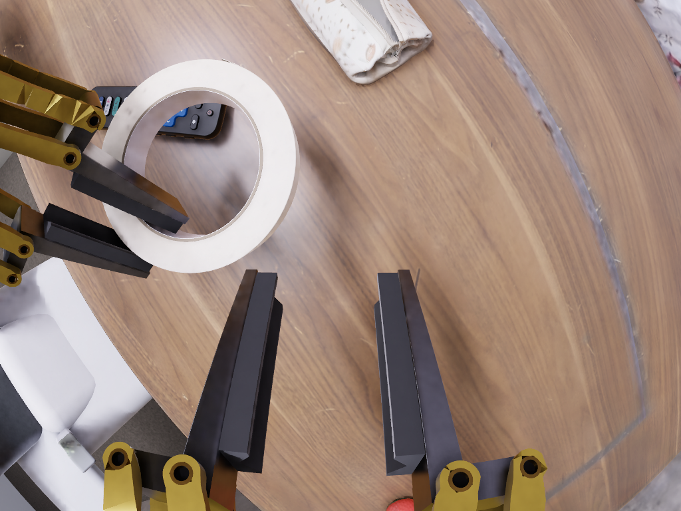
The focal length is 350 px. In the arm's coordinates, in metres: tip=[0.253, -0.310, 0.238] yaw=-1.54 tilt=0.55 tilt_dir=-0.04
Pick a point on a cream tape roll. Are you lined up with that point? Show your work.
Cream tape roll: pixel (139, 116)
Spot straight below the gripper: (326, 245)
Error right in the image ≈ -0.102 m
Error up in the image ≈ 0.084 m
Image right, in the arm's axes = (cos(yaw), sin(yaw)) = (cos(-1.54), sin(-1.54)) = (0.031, -1.000)
Image up, in the arm's axes = (-sin(yaw), cos(yaw)) = (1.000, 0.031)
Move = error right * image right + error up * image up = -0.102 * (0.031, -1.000) + 0.084 * (1.000, 0.031) = (0.081, 0.105) m
Target = tip + move = (0.253, -0.310) + (0.081, 0.105) = (0.334, -0.205) m
Distance to move = sqrt(0.081^2 + 0.105^2) = 0.133 m
Lined up (within 0.02 m)? 0.133 >= 0.02, so no
